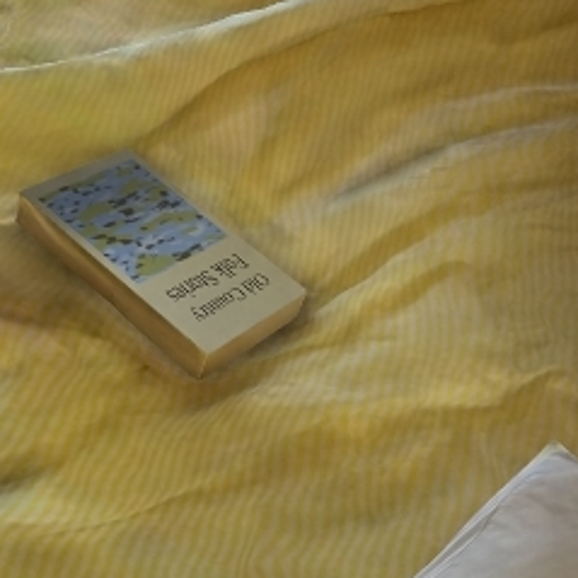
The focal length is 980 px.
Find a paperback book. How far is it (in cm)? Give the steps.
Position in the image: (182, 281)
Edge pixels: (65, 172), (258, 341)
Size in the image = √((258 - 65)² + (341 - 172)²) = 257 px
Actual size ≈ 20.4 cm
Depth = focal length × actual size / size in the image = 980 × 20.4 / 257 = 77.8 cm
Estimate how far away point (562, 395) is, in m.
0.720
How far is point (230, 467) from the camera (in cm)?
63.8
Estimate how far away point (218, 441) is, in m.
0.650
